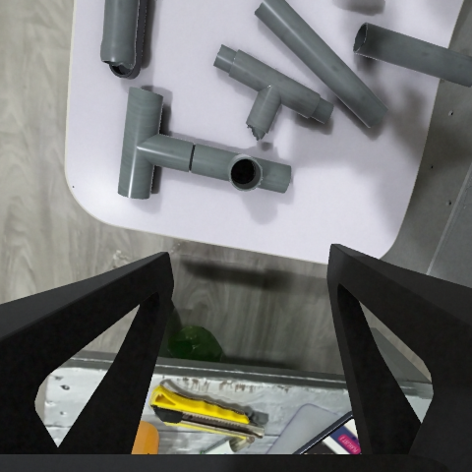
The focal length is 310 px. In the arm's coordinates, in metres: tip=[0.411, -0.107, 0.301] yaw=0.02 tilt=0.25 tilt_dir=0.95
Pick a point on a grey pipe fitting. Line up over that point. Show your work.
Grey pipe fitting: pixel (261, 176)
Spot straight below the gripper: (226, 179)
Offset right in the image ≈ 0.030 m
Offset up in the image ≈ 0.007 m
Image right, in the arm's axes = (cos(yaw), sin(yaw)) = (cos(0.02), sin(0.02)) = (1.000, 0.020)
Image up, in the arm's axes = (-sin(yaw), cos(yaw)) = (-0.020, 1.000)
Move = offset right × image right + offset up × image up = 0.030 × (1.000, 0.020) + 0.007 × (-0.020, 1.000) = (0.030, 0.008) m
Target = tip + move = (0.411, -0.107) + (0.030, 0.008) = (0.441, -0.099) m
Length of the move = √(0.030² + 0.008²) = 0.031 m
Lined up before the move (within 0.02 m)? 0.031 ≥ 0.02, so no
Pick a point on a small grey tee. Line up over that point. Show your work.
Small grey tee: pixel (273, 94)
Spot straight below the gripper: (226, 179)
Offset right in the image ≈ 0.049 m
Offset up in the image ≈ 0.082 m
Image right, in the arm's axes = (cos(yaw), sin(yaw)) = (cos(0.02), sin(0.02)) = (1.000, 0.020)
Image up, in the arm's axes = (-sin(yaw), cos(yaw)) = (-0.020, 1.000)
Move = offset right × image right + offset up × image up = 0.049 × (1.000, 0.020) + 0.082 × (-0.020, 1.000) = (0.047, 0.083) m
Target = tip + move = (0.411, -0.107) + (0.047, 0.083) = (0.458, -0.024) m
Length of the move = √(0.047² + 0.083²) = 0.095 m
Lined up before the move (within 0.02 m)? 0.095 ≥ 0.02, so no
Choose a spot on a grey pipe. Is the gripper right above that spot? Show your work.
Grey pipe: pixel (365, 45)
Spot straight below the gripper: (226, 179)
Offset right in the image ≈ 0.141 m
Offset up in the image ≈ 0.129 m
Image right, in the arm's axes = (cos(yaw), sin(yaw)) = (cos(0.02), sin(0.02)) = (1.000, 0.020)
Image up, in the arm's axes = (-sin(yaw), cos(yaw)) = (-0.020, 1.000)
Move = offset right × image right + offset up × image up = 0.141 × (1.000, 0.020) + 0.129 × (-0.020, 1.000) = (0.138, 0.132) m
Target = tip + move = (0.411, -0.107) + (0.138, 0.132) = (0.549, 0.025) m
Length of the move = √(0.138² + 0.132²) = 0.191 m
Lined up (within 0.02 m)? 0.191 ≥ 0.02, so no
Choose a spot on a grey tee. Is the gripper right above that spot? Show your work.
Grey tee: pixel (147, 120)
Spot straight below the gripper: (226, 179)
Offset right in the image ≈ -0.073 m
Offset up in the image ≈ 0.057 m
Image right, in the arm's axes = (cos(yaw), sin(yaw)) = (cos(0.02), sin(0.02)) = (1.000, 0.020)
Image up, in the arm's axes = (-sin(yaw), cos(yaw)) = (-0.020, 1.000)
Move = offset right × image right + offset up × image up = -0.073 × (1.000, 0.020) + 0.057 × (-0.020, 1.000) = (-0.074, 0.056) m
Target = tip + move = (0.411, -0.107) + (-0.074, 0.056) = (0.337, -0.051) m
Length of the move = √((-0.074)² + 0.056²) = 0.093 m
Lined up (within 0.02 m)? 0.093 ≥ 0.02, so no
